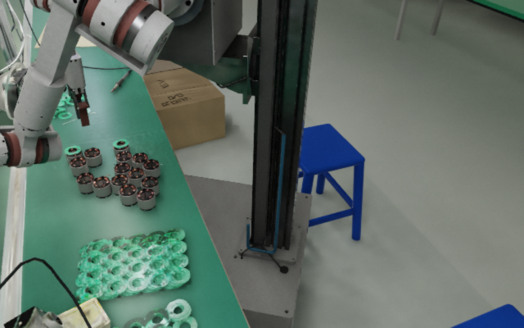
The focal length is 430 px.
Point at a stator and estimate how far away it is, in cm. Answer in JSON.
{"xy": [101, 190], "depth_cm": 107.6}
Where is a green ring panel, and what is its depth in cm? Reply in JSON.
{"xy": [102, 285], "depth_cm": 86.1}
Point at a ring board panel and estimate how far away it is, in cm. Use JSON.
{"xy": [147, 321], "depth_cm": 80.3}
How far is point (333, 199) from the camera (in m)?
2.258
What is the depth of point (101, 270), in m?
0.892
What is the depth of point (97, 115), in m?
1.424
